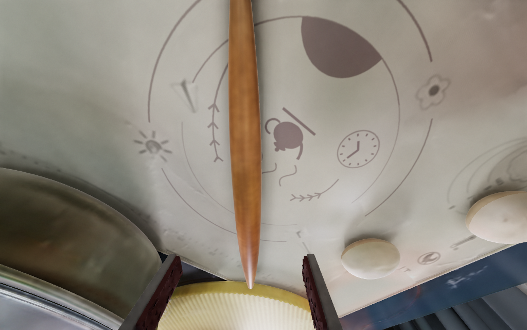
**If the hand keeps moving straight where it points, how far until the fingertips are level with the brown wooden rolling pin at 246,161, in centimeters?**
4.0 cm

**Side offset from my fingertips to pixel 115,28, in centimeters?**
9.0 cm left

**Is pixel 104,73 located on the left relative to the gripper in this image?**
Yes

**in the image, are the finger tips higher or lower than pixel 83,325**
Higher

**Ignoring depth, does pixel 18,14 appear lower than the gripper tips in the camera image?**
No

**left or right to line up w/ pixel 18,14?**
Left

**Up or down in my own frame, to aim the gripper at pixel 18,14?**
Up

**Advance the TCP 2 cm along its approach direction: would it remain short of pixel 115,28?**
Yes

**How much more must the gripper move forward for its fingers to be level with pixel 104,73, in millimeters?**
59 mm

